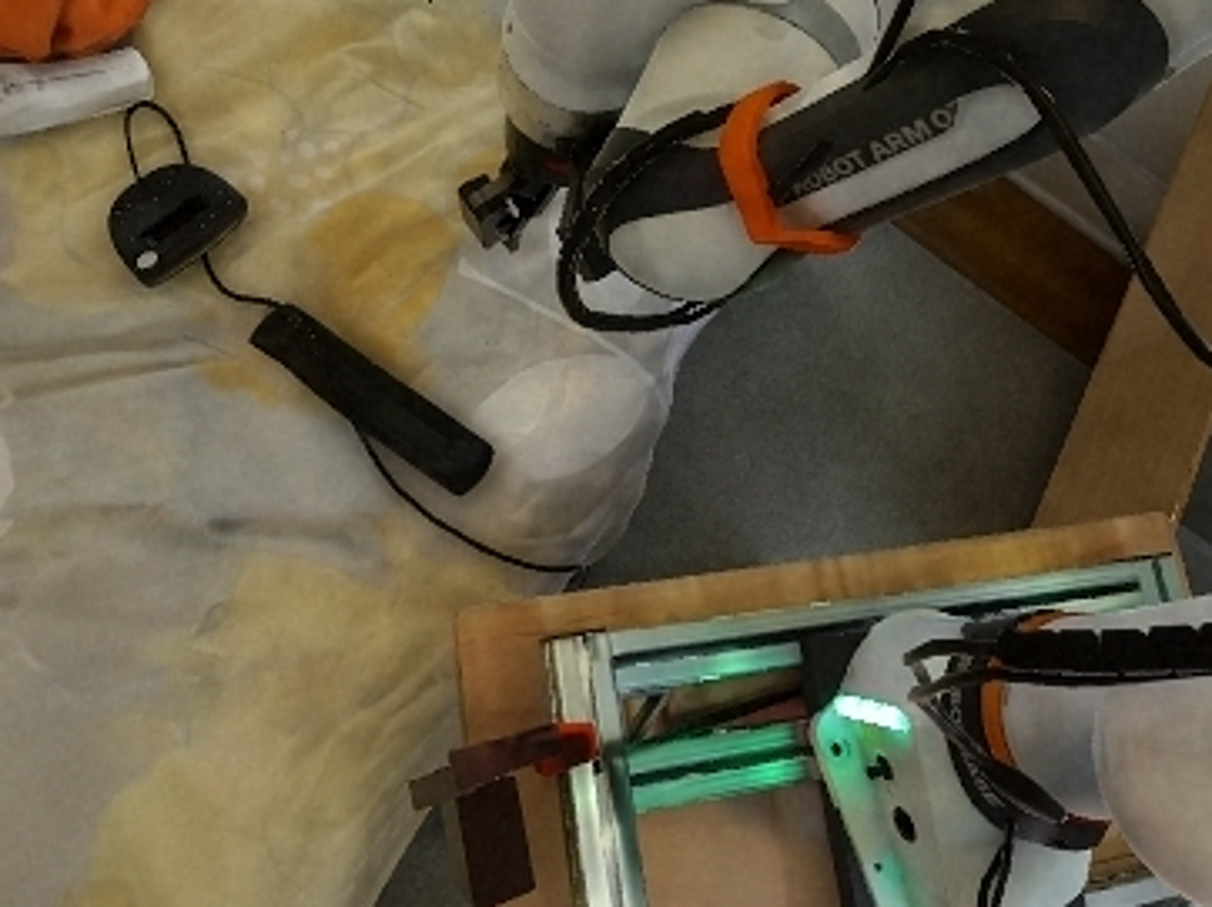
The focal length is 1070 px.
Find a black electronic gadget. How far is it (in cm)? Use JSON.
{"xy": [175, 202], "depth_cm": 82.6}
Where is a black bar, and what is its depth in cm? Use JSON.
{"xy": [400, 409], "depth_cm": 84.2}
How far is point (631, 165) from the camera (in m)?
0.446
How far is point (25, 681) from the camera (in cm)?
74.4
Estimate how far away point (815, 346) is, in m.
1.767
